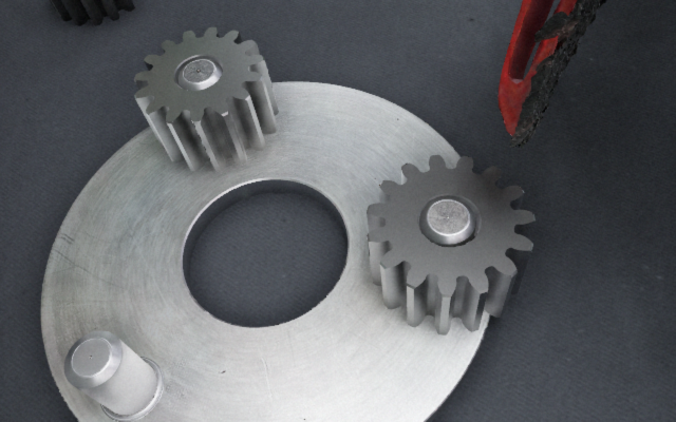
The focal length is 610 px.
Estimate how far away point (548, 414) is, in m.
0.159
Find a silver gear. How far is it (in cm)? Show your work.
Location: (217, 137)
Opposite edges: (180, 43), (246, 162)
Size in pixels = √((246 - 180)² + (162 - 43)²) = 136 px
True size ≈ 4.4 cm
Distance from the camera = focal length · true size / size in pixels = 610 · 4.4 / 136 = 19.7 cm
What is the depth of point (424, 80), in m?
0.227
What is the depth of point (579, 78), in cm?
21.9
